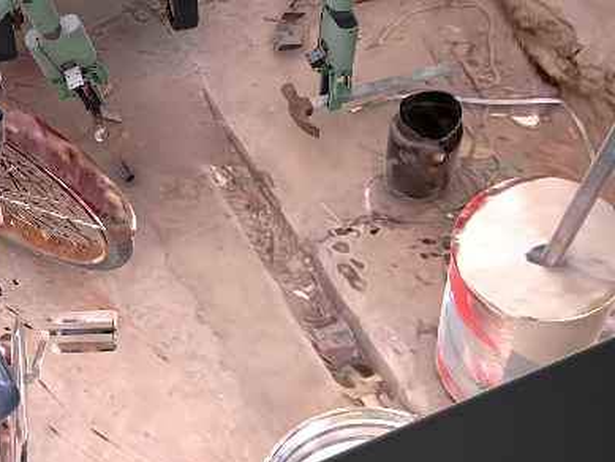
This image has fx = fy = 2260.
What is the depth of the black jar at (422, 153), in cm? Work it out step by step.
Actual size ≈ 19.7 cm
Edge pixels: (417, 199), (430, 90)
Size in the image = √((430 - 417)² + (199 - 90)²) = 110 px
Distance from the camera = focal length · actual size / size in the image = 2260 · 19.7 / 110 = 404.7 cm
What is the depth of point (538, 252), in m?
3.52
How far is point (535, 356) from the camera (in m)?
3.54
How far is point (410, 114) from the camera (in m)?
4.01
